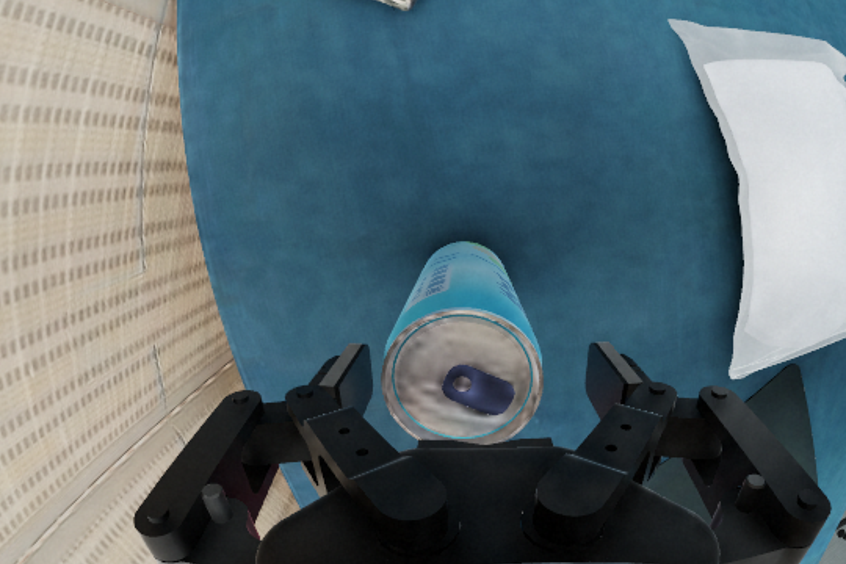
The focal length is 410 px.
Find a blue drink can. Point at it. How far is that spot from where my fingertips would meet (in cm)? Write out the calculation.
Where the fingertips would meet: at (479, 362), depth ~ 15.5 cm
Blue drink can: at (475, 362), depth ~ 13.0 cm
Ahead = object depth - fingertip depth = 13.0 - 15.5 = -2.5 cm
Right of the fingertips ~ -0.1 cm
Down from the fingertips ~ -0.5 cm
Total distance = sqrt(ahead**2 + right**2 + down**2) = sqrt((-2.5)**2 + (-0.1)**2 + (-0.5)**2) = 2.6 cm
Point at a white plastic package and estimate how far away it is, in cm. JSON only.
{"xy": [815, 221], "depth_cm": 21.0}
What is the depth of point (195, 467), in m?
0.07
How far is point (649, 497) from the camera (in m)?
0.07
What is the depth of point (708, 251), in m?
0.27
